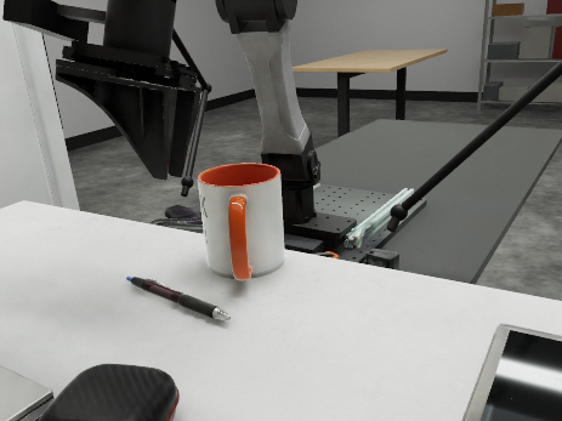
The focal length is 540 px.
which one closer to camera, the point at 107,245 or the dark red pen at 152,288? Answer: dark red pen at 152,288
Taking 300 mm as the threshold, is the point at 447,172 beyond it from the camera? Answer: Yes
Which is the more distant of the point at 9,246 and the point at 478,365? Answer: point at 9,246
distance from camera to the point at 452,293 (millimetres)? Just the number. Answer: 490
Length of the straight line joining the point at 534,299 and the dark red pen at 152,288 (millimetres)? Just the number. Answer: 346
